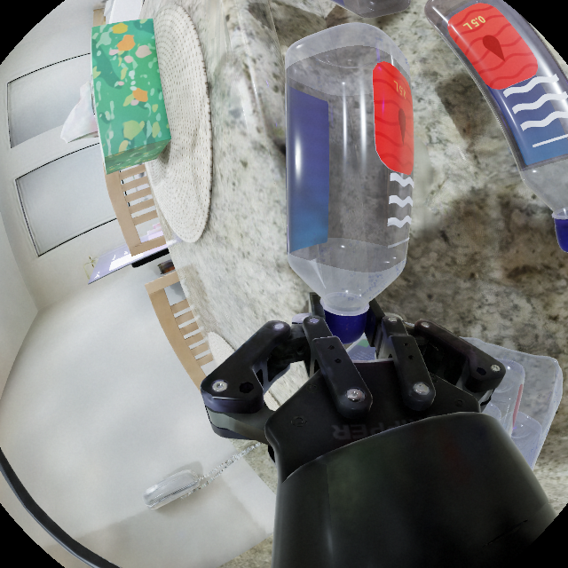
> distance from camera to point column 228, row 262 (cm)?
28.2 centimeters
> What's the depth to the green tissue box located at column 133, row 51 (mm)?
182 millimeters
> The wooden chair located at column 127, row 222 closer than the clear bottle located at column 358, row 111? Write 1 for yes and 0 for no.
0
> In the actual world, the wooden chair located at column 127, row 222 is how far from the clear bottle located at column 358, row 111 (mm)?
898 millimeters
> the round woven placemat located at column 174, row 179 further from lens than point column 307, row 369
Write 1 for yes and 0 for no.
1
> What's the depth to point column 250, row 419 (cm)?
7.8 centimeters
